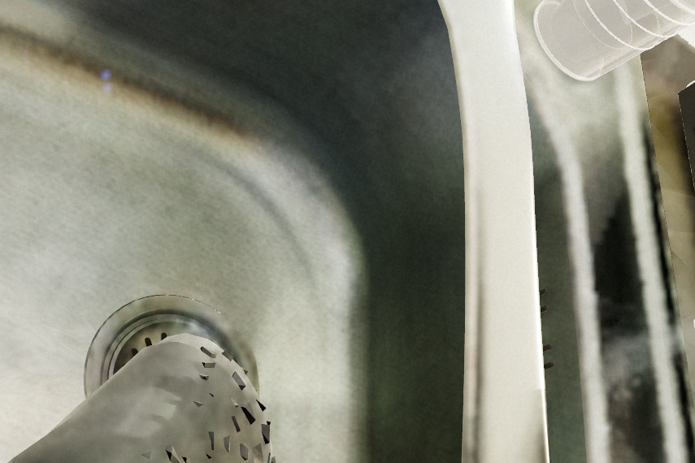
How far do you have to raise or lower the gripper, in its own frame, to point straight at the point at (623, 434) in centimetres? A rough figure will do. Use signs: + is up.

-21

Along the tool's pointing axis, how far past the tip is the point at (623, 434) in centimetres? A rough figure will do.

29

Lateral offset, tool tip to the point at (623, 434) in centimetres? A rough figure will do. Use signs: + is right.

9

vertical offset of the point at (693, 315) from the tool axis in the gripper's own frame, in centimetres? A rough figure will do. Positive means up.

-19

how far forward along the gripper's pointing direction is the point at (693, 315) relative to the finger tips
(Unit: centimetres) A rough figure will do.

37

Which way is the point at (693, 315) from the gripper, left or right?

right

